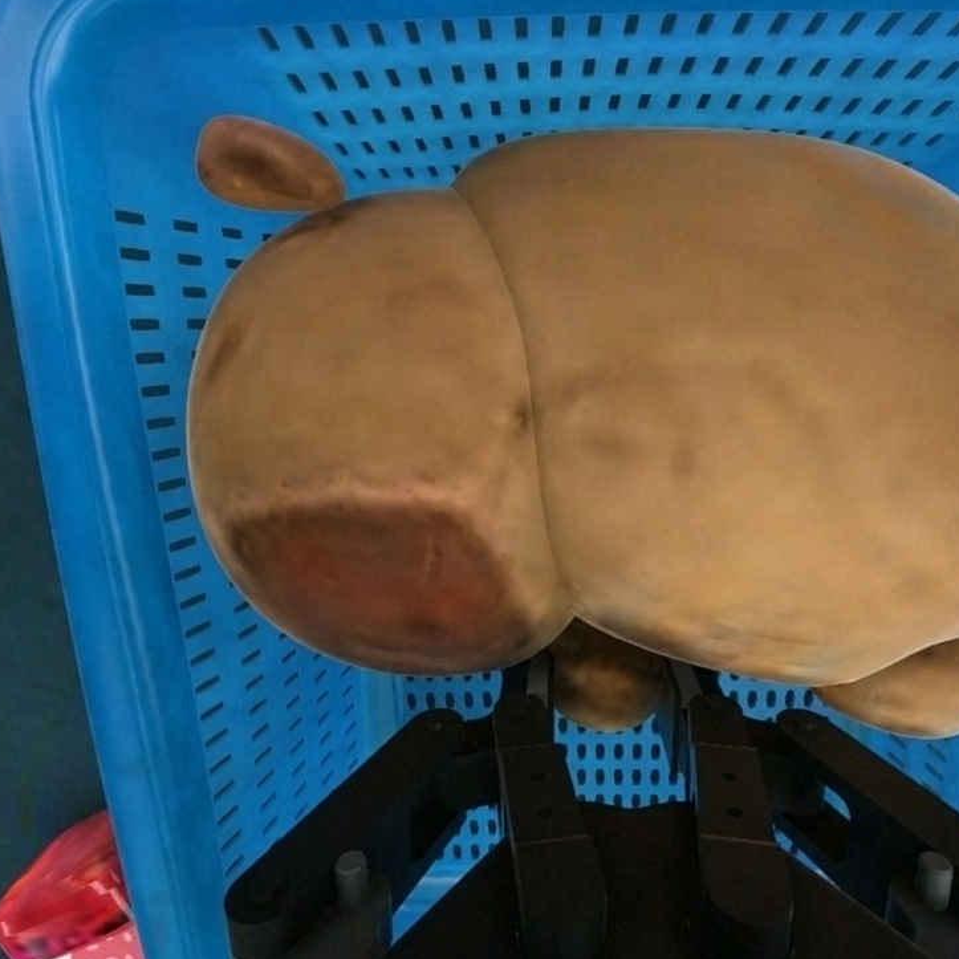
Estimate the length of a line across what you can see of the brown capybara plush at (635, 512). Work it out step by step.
Physical span: about 14.0 cm
Endpoints: (630, 727), (645, 127)
Apparent span = sqrt((645 - 630)^2 + (727 - 127)^2) = 600 px
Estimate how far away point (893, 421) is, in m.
0.118
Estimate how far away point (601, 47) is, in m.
0.141
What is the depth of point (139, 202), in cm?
14.5
